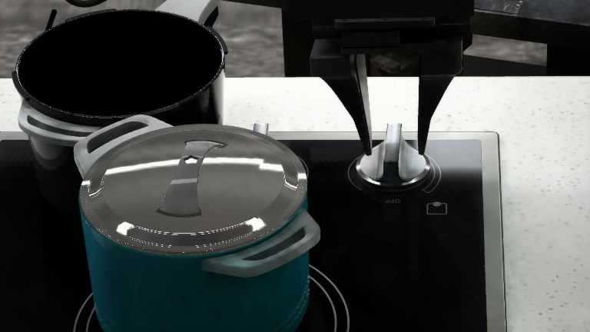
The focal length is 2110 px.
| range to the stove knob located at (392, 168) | 45.8 in |
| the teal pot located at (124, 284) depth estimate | 40.0 in |
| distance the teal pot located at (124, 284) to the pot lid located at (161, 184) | 2.1 in |
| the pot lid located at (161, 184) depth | 40.6 in |
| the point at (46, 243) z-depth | 45.1 in |
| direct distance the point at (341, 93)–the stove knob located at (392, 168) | 2.8 in |
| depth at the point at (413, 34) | 41.9 in |
